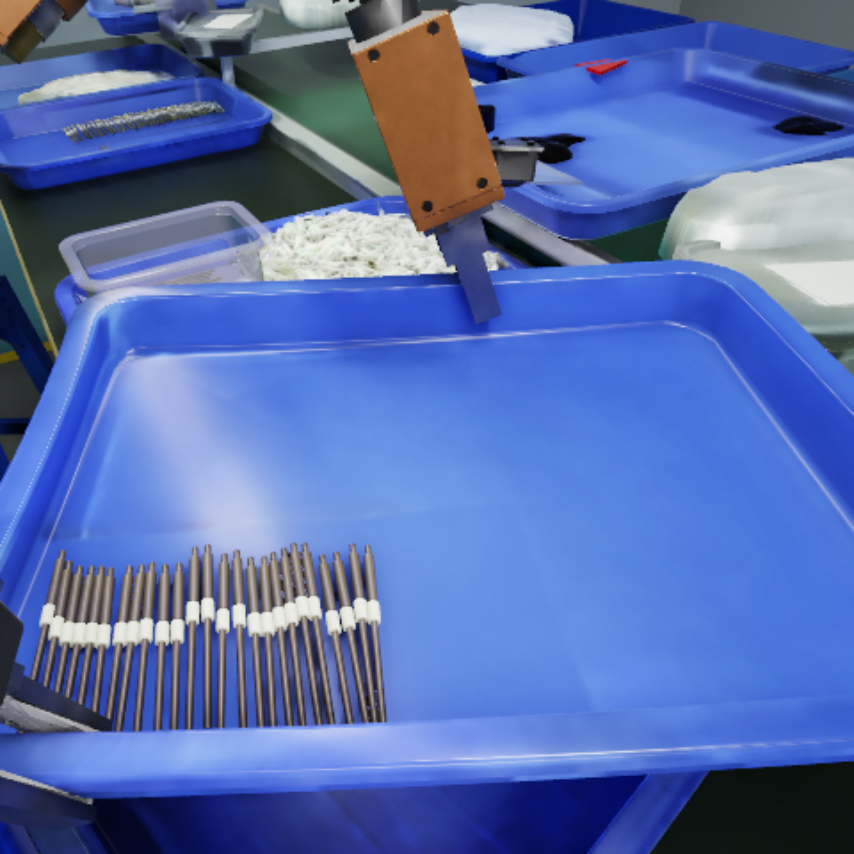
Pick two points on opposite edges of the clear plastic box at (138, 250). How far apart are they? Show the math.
Actual span ≈ 18.9 cm
Opposite edges: (62, 259), (273, 237)
Span in pixels = √((273 − 62)² + (259 − 237)²) = 212 px
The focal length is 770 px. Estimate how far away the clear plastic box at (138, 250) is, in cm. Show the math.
Depth = focal length × actual span ÷ span in pixels = 770 × 18.9 ÷ 212 = 68.6 cm
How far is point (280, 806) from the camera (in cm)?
36.9
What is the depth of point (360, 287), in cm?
45.7
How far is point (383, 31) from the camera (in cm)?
37.7
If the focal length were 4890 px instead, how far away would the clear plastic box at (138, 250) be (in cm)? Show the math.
Depth = focal length × actual span ÷ span in pixels = 4890 × 18.9 ÷ 212 = 435.9 cm
